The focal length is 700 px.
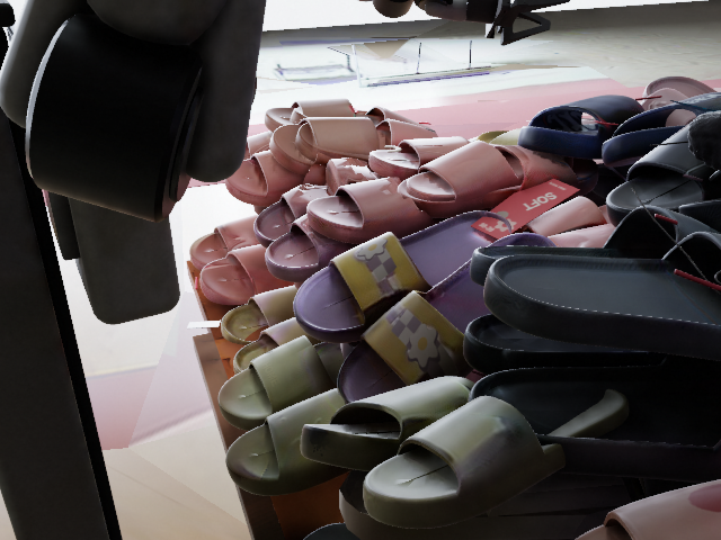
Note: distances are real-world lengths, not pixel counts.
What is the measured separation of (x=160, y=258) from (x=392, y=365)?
27.0cm

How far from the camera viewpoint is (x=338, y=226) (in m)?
0.786

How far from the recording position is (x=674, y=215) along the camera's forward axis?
549mm

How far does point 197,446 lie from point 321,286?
1.313 metres

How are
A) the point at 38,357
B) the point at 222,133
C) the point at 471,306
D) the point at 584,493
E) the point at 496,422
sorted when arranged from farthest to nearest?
1. the point at 38,357
2. the point at 471,306
3. the point at 584,493
4. the point at 496,422
5. the point at 222,133

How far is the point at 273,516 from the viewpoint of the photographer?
67.9 cm

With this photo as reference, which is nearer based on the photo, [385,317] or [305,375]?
[385,317]

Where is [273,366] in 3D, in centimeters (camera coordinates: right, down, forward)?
(-9.7, 10.7, 77.3)

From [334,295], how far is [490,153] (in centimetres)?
25.4

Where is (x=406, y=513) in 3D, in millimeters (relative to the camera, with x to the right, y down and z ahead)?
(27, 145, 416)

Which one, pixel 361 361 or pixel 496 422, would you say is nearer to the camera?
pixel 496 422

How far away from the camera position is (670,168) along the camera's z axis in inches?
25.32

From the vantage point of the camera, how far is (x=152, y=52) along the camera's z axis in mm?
310

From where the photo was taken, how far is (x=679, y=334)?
442mm

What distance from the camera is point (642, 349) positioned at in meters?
0.450

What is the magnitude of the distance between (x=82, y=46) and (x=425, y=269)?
50.1 centimetres

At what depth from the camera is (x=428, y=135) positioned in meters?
1.003
